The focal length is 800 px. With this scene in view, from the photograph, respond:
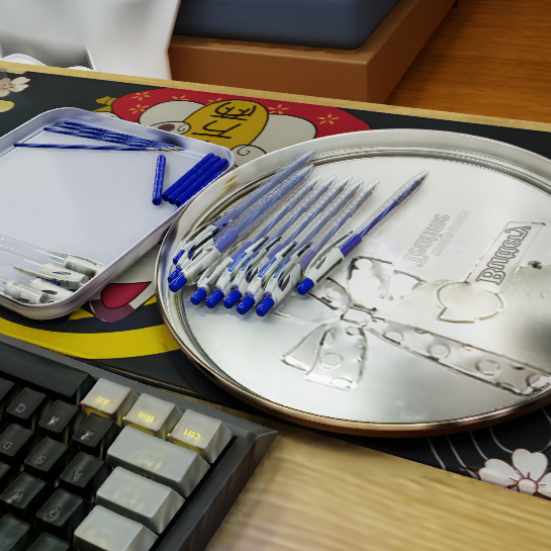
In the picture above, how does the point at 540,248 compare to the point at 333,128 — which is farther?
the point at 333,128

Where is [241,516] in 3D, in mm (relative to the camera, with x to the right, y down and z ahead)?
(-14, 101, 336)

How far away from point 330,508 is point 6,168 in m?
0.367

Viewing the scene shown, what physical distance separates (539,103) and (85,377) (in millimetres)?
1986

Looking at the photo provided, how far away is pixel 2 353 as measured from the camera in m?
0.379

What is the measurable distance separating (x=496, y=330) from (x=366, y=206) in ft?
0.423

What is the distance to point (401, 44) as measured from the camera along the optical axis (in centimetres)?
207.6

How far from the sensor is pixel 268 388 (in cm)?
38.4

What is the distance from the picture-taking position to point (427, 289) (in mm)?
429

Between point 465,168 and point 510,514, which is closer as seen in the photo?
point 510,514

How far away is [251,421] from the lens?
37.6 cm

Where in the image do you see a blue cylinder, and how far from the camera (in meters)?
(184, 180), 0.528 meters

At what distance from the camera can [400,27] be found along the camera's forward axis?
2.039 meters

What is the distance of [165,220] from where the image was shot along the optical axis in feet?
1.587

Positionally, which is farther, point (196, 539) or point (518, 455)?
point (518, 455)

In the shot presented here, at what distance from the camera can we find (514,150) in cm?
50.5

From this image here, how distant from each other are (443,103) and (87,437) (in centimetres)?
198.3

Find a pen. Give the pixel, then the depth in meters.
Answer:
(403, 192), 0.486 meters

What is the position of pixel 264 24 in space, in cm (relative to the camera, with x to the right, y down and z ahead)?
(-2.7, -60.2, 193.1)
